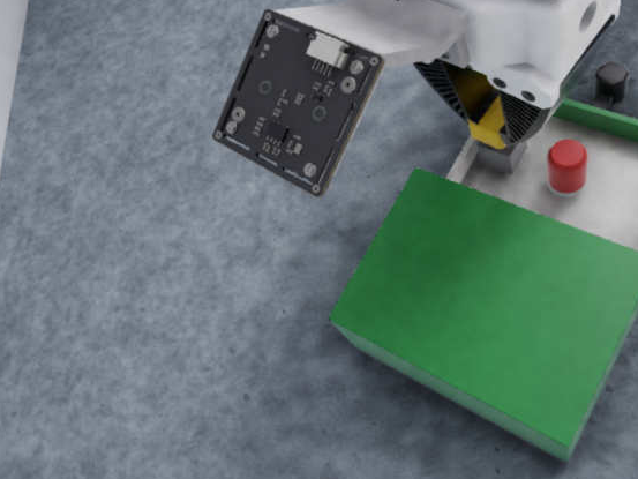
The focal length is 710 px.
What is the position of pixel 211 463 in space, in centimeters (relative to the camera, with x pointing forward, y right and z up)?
(30.8, -4.7, -9.7)

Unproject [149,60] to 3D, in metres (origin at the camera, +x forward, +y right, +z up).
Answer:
(0.415, -0.102, 0.107)

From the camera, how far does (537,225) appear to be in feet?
0.849

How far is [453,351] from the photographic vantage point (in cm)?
25.0

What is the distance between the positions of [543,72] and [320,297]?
0.151 m

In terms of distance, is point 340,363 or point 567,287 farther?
point 340,363

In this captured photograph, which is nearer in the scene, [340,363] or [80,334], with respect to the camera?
[340,363]

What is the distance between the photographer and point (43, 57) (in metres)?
0.445

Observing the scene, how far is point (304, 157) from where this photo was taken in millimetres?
178

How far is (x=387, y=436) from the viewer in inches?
11.48

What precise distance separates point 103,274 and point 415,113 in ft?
0.590

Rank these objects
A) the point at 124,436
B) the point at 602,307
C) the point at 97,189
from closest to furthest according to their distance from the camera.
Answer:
1. the point at 602,307
2. the point at 124,436
3. the point at 97,189

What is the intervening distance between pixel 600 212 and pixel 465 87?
0.260 ft

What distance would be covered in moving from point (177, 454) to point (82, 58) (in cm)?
25.6

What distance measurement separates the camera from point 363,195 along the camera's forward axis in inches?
13.28

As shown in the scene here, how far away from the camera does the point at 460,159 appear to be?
1.006 feet

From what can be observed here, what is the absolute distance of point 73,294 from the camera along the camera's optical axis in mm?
365
